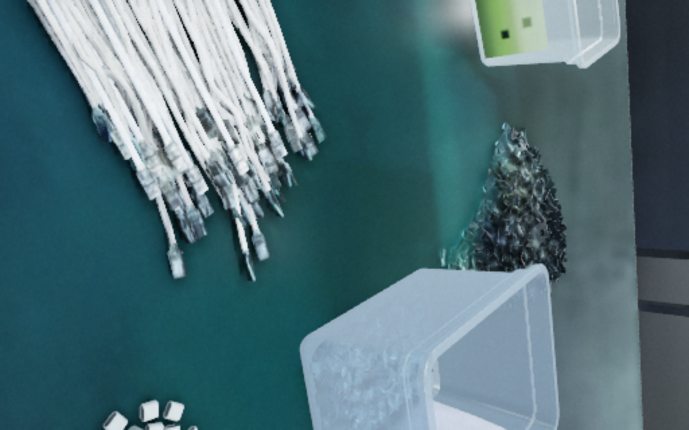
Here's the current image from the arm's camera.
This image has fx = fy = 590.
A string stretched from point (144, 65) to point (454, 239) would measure 386 mm.
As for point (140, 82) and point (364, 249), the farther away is point (364, 249).
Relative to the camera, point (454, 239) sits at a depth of 630 mm.
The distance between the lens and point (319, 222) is 468 mm.
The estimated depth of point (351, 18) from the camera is 492 mm.
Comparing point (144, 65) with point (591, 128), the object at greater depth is point (591, 128).
